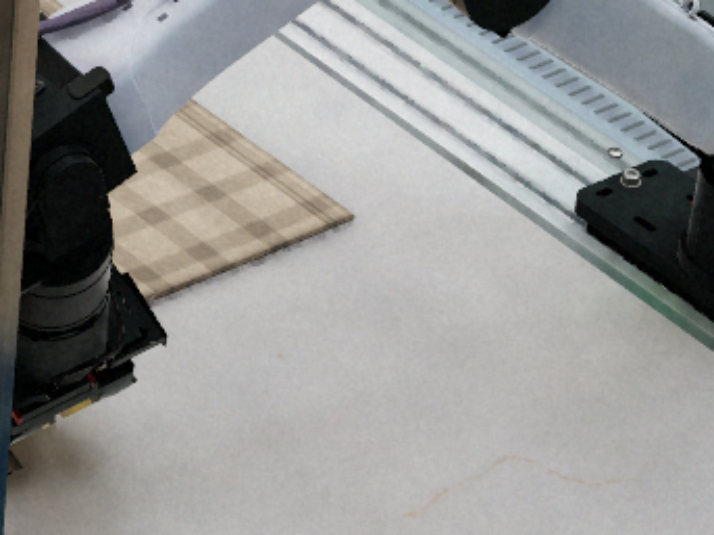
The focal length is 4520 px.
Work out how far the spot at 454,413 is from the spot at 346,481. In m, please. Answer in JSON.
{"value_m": 0.09}
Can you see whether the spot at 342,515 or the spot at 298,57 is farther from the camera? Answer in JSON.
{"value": "spot at 298,57"}
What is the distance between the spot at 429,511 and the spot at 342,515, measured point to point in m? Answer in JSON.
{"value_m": 0.04}
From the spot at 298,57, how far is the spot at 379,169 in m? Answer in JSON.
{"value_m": 0.12}
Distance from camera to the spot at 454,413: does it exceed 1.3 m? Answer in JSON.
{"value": true}
